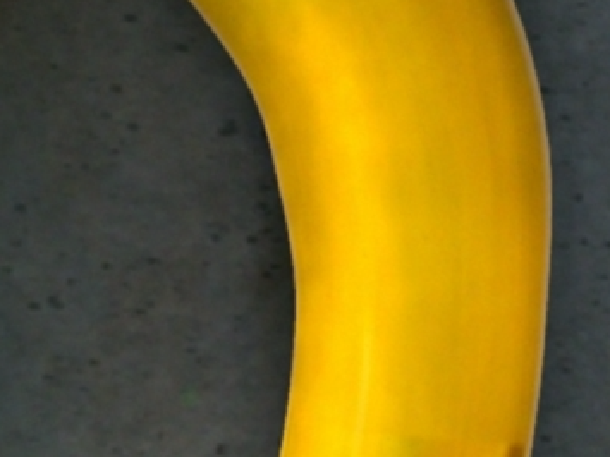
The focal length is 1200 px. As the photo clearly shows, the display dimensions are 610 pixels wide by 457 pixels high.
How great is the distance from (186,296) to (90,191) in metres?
0.02

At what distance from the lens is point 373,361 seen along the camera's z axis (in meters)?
0.17

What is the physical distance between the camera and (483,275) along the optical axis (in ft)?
0.56

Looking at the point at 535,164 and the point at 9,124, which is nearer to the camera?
the point at 535,164

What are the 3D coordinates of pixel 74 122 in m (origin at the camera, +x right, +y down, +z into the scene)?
(-0.039, -0.018, 0.206)

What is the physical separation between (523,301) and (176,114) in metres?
0.07

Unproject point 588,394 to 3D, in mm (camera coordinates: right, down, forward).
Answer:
(49, 29, 206)

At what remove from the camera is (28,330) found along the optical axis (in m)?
0.21

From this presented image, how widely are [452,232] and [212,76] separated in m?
0.06

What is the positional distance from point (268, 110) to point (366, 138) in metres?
0.02

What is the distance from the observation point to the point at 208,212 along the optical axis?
0.21m

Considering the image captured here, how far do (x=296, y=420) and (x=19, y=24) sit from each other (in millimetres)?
82

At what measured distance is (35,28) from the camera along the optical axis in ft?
0.67

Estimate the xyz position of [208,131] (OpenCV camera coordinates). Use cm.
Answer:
(-1.6, -1.6, 20.6)

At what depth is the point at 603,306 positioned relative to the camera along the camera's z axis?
0.20 m

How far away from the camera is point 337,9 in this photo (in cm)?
16.5

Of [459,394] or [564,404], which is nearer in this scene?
[459,394]

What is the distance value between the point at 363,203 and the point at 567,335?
5.7cm

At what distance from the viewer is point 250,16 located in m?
0.17

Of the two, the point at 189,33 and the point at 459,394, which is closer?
the point at 459,394

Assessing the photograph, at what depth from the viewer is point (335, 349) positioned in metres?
0.17
